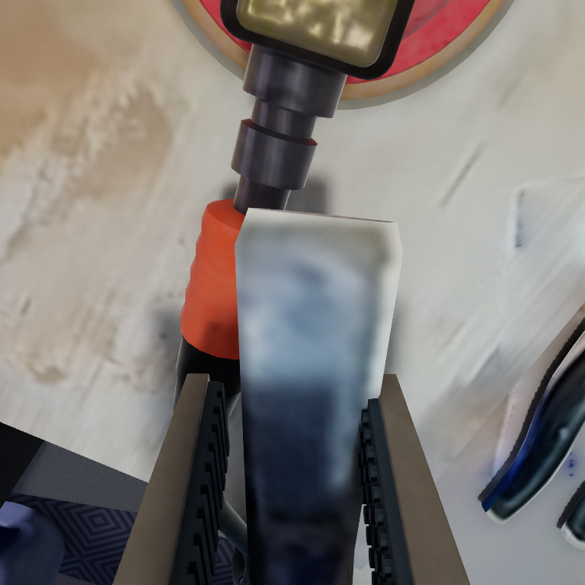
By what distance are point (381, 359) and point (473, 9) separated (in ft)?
0.406

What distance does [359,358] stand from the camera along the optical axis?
0.315 feet

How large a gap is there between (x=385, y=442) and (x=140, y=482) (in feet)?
2.845

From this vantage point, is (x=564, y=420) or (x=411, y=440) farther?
(x=564, y=420)

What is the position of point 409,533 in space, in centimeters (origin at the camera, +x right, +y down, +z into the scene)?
(1.7, 3.5, 7.7)

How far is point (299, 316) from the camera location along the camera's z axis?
0.302 ft

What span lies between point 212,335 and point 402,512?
77 millimetres

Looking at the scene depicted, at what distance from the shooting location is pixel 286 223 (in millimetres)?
84

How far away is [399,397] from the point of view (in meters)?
0.100

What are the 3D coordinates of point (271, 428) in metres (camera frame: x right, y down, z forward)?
(-0.004, 0.027, 0.105)

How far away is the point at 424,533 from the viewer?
77mm

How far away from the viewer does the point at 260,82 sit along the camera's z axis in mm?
113

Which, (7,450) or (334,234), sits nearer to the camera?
(334,234)

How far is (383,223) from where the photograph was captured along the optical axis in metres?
0.083

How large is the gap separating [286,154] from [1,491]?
63.1cm

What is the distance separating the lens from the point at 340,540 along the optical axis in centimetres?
12.0

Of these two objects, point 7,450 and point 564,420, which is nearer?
point 564,420
